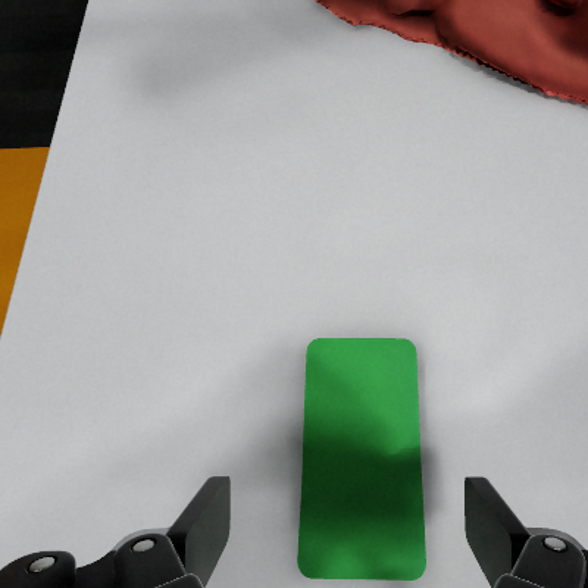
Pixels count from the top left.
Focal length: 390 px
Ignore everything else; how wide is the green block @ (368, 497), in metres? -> Around 0.05 metres across.
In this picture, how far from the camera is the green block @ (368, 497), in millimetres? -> It's roughly 172 millimetres from the lens.
